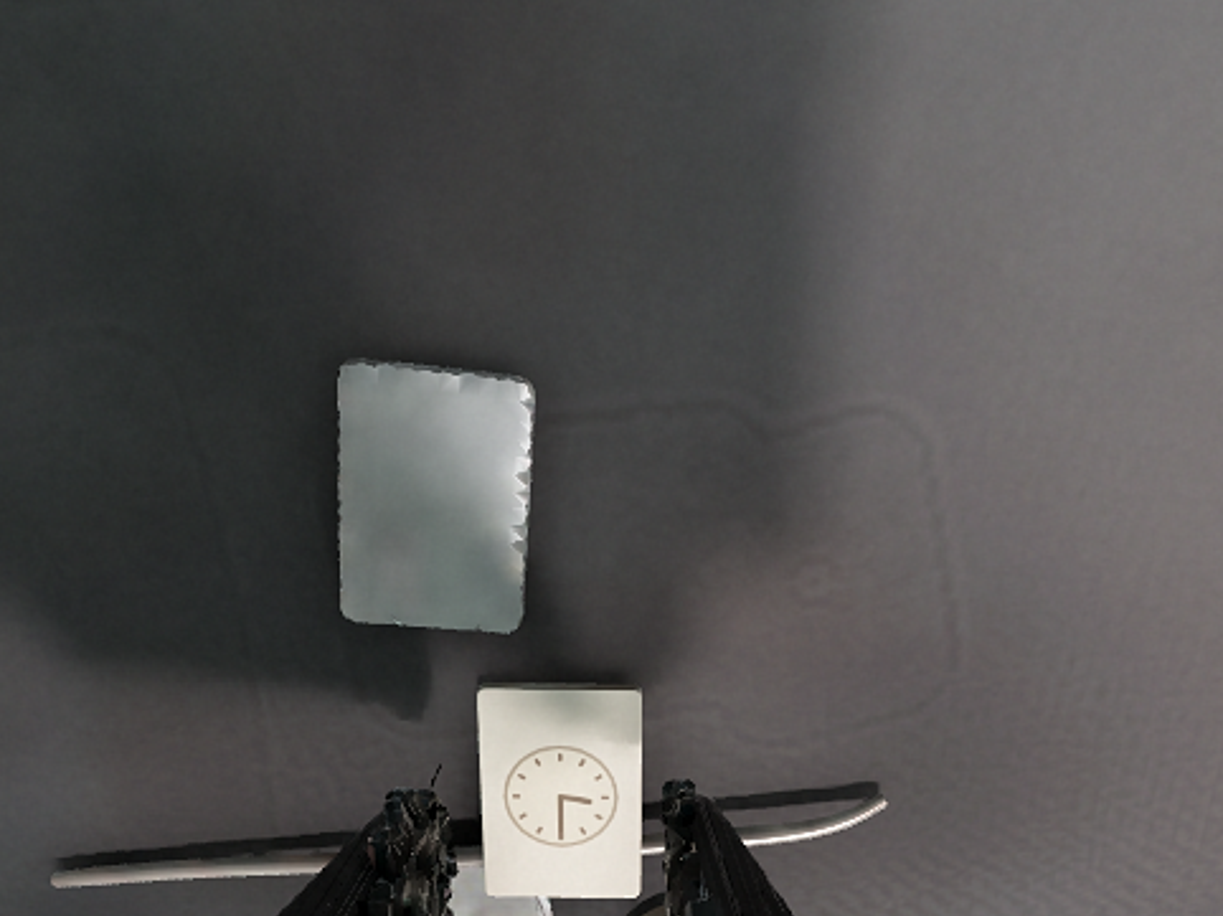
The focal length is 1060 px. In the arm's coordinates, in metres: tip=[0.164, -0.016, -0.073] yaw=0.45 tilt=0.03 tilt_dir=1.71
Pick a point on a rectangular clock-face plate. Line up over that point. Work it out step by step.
Rectangular clock-face plate: pixel (584, 782)
Going straight down, the gripper lands at: (560, 736)
Offset right in the image: about 0.003 m
Offset up in the image: about -0.006 m
Image right, in the arm's axes = (cos(yaw), sin(yaw)) = (cos(0.45), sin(0.45)) = (0.900, 0.435)
Image up, in the arm's axes = (-sin(yaw), cos(yaw)) = (-0.435, 0.900)
Move = offset right * image right + offset up * image up = 0.003 * (0.900, 0.435) + (-0.006) * (-0.435, 0.900) = (0.005, -0.004) m
Goal = tip + move = (0.164, -0.016) + (0.005, -0.004) = (0.169, -0.020) m
Distance to move = sqrt(0.005^2 + (-0.004)^2) = 0.006 m
Lined up before moving (within 0.02 m)? 0.006 < 0.02, so yes
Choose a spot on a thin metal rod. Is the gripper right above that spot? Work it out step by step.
Thin metal rod: pixel (168, 871)
Going straight down, the gripper lands at: (560, 736)
Offset right in the image: about -0.049 m
Offset up in the image: about -0.021 m
Image right, in the arm's axes = (cos(yaw), sin(yaw)) = (cos(0.45), sin(0.45)) = (0.900, 0.435)
Image up, in the arm's axes = (-sin(yaw), cos(yaw)) = (-0.435, 0.900)
Move = offset right * image right + offset up * image up = -0.049 * (0.900, 0.435) + (-0.021) * (-0.435, 0.900) = (-0.035, -0.040) m
Goal = tip + move = (0.164, -0.016) + (-0.035, -0.040) = (0.129, -0.056) m
Distance to move = sqrt((-0.035)^2 + (-0.040)^2) = 0.053 m
Lined up (within 0.02 m)? 0.053 >= 0.02, so no
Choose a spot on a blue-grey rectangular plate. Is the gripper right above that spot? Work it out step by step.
Blue-grey rectangular plate: pixel (468, 551)
Going straight down, the gripper lands at: (560, 736)
Offset right in the image: about -0.009 m
Offset up in the image: about 0.024 m
Image right, in the arm's axes = (cos(yaw), sin(yaw)) = (cos(0.45), sin(0.45)) = (0.900, 0.435)
Image up, in the arm's axes = (-sin(yaw), cos(yaw)) = (-0.435, 0.900)
Move = offset right * image right + offset up * image up = -0.009 * (0.900, 0.435) + 0.024 * (-0.435, 0.900) = (-0.019, 0.018) m
Goal = tip + move = (0.164, -0.016) + (-0.019, 0.018) = (0.145, 0.002) m
Distance to move = sqrt((-0.019)^2 + 0.018^2) = 0.026 m
Lined up (within 0.02 m)? 0.026 >= 0.02, so no
